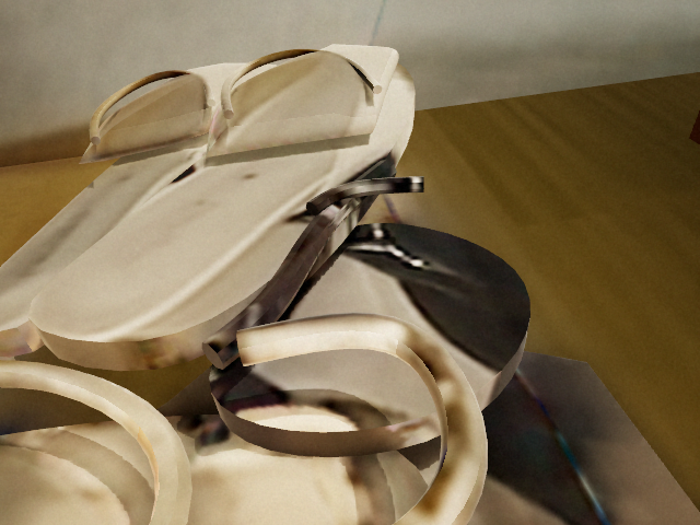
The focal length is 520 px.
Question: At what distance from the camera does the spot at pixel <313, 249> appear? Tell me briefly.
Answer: I'd say 16.7 cm.

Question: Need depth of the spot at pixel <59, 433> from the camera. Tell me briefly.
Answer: Close to 16.2 cm.

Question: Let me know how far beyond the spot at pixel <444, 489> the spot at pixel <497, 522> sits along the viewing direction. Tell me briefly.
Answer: It's 6.5 cm farther away.

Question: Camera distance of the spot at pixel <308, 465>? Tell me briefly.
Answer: Around 14.6 cm.

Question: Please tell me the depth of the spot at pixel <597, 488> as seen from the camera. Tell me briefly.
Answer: Somewhere near 16.3 cm.

